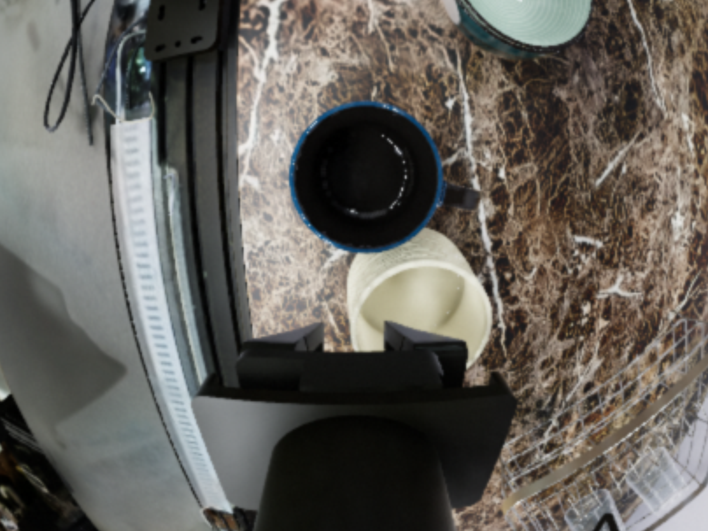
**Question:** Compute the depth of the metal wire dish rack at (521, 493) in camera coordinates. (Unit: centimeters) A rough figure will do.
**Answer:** About 23 cm

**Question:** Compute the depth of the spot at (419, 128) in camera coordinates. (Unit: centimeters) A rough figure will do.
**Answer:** About 18 cm

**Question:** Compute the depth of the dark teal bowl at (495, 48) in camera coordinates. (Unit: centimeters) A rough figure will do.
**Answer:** About 19 cm

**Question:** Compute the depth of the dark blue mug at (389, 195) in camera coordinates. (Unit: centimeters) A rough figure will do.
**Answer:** About 26 cm

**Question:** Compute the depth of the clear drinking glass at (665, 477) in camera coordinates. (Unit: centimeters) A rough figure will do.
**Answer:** About 29 cm

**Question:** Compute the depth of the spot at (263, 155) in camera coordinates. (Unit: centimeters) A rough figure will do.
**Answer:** About 26 cm

